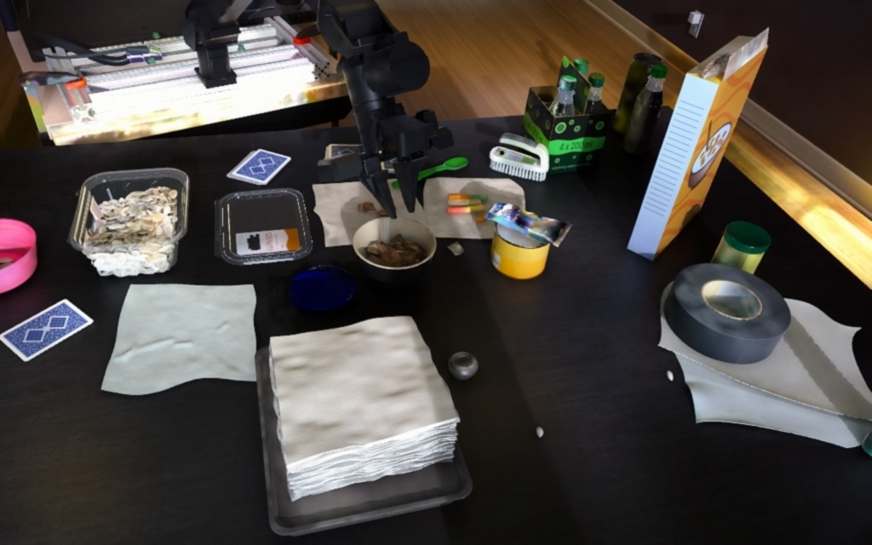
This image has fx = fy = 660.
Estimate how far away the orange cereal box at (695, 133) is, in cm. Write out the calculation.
Physical span: about 33.6 cm
Edge pixels: (645, 257), (736, 36)
Apparent span = sqrt((736 - 645)^2 + (257 - 36)^2) = 239 px
Distance = focal length * physical span / apparent span = 660 * 33.6 / 239 = 92.8 cm
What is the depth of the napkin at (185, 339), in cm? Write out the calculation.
Physical span: about 16.9 cm
Edge pixels: (115, 339), (256, 339)
Apparent span = 256 - 115 = 141 px
Distance = focal length * physical span / apparent span = 660 * 16.9 / 141 = 79.1 cm
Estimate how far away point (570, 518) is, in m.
0.687
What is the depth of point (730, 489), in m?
0.728
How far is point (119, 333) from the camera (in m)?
0.821
